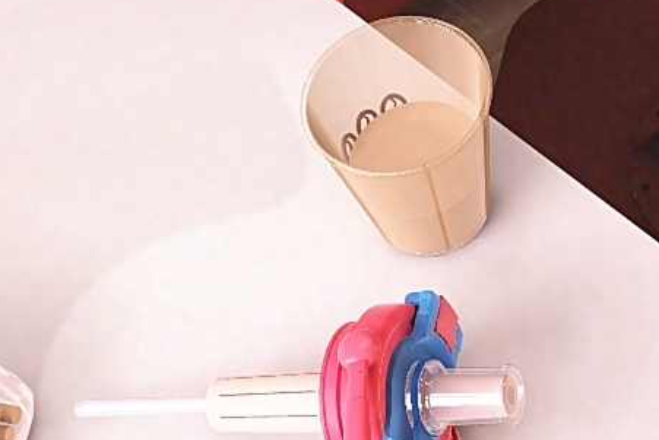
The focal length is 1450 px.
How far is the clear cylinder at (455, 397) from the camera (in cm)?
64.0
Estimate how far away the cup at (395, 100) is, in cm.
75.3
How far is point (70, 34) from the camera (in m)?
0.89
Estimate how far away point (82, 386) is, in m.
0.77
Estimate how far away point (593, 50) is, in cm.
151.7
